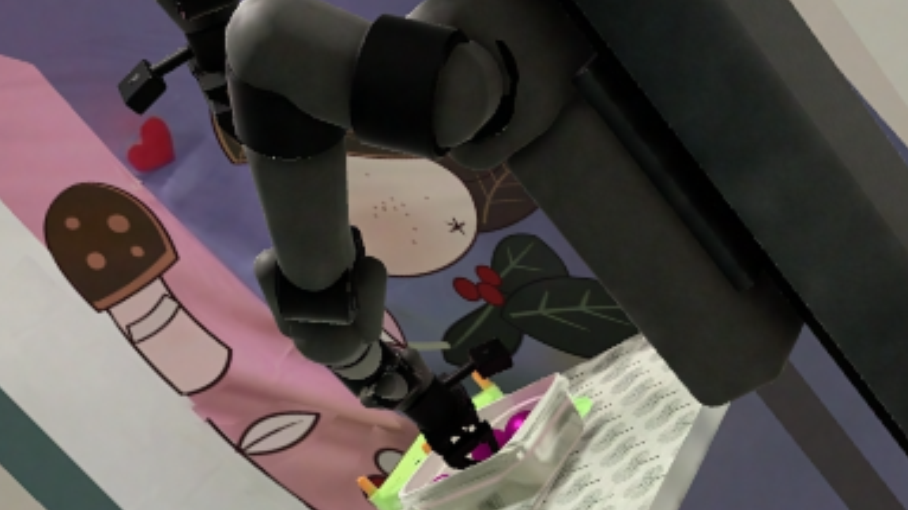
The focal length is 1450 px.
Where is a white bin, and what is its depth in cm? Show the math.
Pixel: (563, 423)
Edges: (400, 502), (581, 417)
Size in the image = sqrt((581 - 400)^2 + (502 - 417)^2) = 200 px
Actual size: about 23.8 cm
Distance from the camera = focal length * actual size / size in the image = 1450 * 23.8 / 200 = 172.6 cm
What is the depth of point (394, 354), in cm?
156.1
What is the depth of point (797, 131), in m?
1.088
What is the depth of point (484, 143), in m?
1.139
